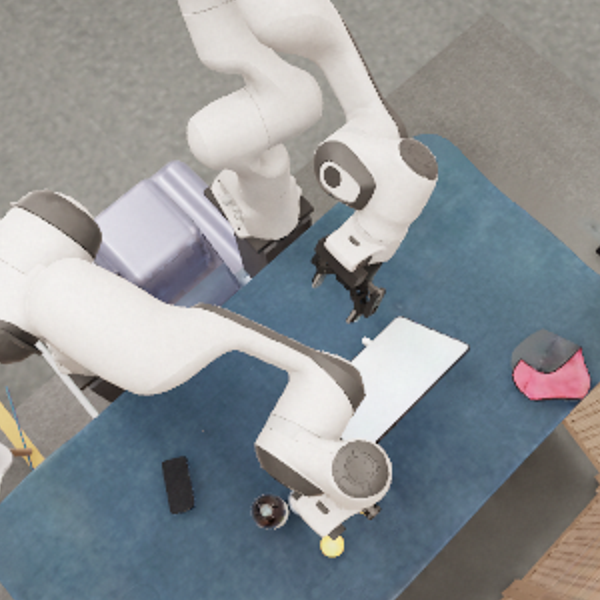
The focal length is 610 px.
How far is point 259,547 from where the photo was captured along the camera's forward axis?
119.4 centimetres

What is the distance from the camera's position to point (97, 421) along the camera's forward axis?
1299 millimetres

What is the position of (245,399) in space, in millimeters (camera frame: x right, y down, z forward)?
(-120, 219, 1309)

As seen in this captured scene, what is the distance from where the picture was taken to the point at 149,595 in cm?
116.5

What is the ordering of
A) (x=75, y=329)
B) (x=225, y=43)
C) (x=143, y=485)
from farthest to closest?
(x=143, y=485)
(x=225, y=43)
(x=75, y=329)

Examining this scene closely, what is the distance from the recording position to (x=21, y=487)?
1251mm

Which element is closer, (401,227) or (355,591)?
(401,227)

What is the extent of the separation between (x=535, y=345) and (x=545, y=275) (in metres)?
0.172

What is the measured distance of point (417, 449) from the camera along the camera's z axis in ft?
4.136

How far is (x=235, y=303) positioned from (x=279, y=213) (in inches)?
8.75

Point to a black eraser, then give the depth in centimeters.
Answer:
[177, 477], 122.8 centimeters

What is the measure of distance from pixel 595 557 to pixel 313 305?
3.229 feet

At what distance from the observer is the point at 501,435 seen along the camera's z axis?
126.7cm

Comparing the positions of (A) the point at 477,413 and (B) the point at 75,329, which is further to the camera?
(A) the point at 477,413

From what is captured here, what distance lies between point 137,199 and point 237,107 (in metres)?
0.465

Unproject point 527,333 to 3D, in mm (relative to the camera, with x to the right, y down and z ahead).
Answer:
(506, 77, 1349)

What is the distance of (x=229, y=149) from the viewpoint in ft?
3.612

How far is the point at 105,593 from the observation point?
3.834 feet
